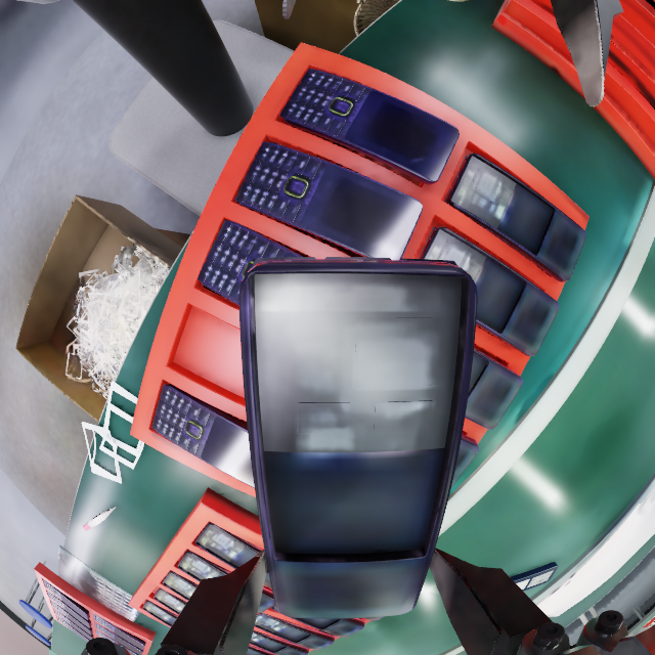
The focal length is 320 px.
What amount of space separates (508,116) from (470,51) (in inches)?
3.05

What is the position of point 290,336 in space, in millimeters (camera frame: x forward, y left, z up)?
(71, 8, -2)

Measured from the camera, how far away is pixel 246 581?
0.06m

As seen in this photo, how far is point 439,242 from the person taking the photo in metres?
0.23

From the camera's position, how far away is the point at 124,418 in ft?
0.92

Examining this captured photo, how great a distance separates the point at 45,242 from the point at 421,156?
1.40 m

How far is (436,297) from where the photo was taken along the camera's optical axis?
70 millimetres

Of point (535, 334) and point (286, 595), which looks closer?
point (286, 595)

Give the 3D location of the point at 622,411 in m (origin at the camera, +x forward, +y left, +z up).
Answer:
(0.293, -0.391, -0.112)

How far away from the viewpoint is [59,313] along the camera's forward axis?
23.43 inches

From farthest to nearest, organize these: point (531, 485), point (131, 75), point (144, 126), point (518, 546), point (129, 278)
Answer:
1. point (131, 75)
2. point (144, 126)
3. point (129, 278)
4. point (518, 546)
5. point (531, 485)

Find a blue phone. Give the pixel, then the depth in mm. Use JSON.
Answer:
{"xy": [332, 108], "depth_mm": 202}

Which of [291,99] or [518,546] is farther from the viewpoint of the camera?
[518,546]

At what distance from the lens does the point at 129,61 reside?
776 millimetres

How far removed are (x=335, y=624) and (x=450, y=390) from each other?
18.01 inches

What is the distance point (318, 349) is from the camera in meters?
0.07

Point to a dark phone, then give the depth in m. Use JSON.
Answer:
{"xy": [351, 388], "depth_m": 0.074}

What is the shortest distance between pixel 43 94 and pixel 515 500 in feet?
6.60

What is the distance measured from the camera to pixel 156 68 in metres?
0.32
